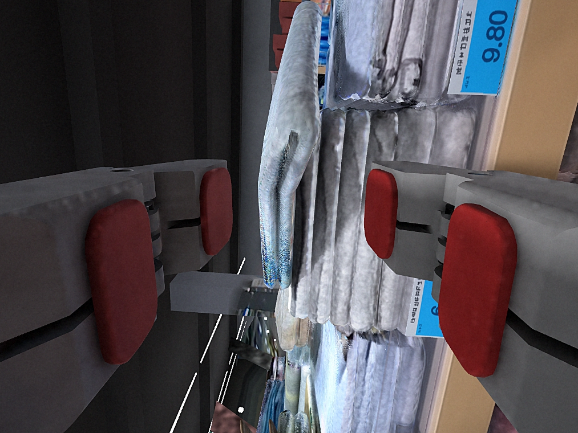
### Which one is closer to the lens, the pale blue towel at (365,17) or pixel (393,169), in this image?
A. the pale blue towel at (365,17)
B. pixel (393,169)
B

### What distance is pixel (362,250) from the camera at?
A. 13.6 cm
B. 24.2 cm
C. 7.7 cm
B

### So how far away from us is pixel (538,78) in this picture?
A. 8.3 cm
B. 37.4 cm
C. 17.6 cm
C

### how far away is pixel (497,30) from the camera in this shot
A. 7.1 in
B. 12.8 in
A

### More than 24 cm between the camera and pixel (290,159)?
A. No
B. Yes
A

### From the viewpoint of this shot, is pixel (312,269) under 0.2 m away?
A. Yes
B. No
B

